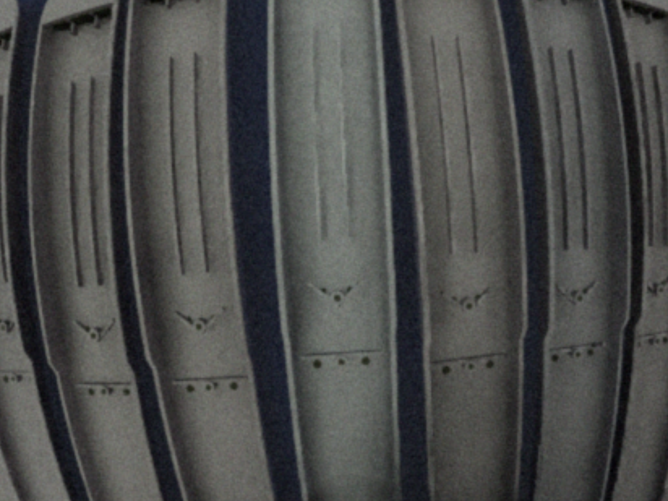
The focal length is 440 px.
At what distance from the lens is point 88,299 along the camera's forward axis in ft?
0.371

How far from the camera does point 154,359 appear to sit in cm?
10.6

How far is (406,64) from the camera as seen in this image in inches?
3.94

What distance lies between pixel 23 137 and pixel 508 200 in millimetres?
147

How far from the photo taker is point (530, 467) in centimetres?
11.7

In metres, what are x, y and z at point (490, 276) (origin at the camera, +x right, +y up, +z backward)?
(0.043, -0.007, -0.113)

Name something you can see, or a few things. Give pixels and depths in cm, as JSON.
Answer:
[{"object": "long white plastic strip", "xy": [565, 52], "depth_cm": 10.8}]

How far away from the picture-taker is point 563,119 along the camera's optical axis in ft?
0.351

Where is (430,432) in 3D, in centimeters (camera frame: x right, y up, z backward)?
(2.6, -4.8, -10.7)

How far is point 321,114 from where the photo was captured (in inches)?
4.33

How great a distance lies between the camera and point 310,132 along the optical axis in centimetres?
11.0

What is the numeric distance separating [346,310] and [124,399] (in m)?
0.072

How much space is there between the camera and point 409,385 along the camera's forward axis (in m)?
0.116

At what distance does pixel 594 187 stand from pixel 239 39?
110 mm

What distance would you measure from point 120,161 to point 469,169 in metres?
0.096
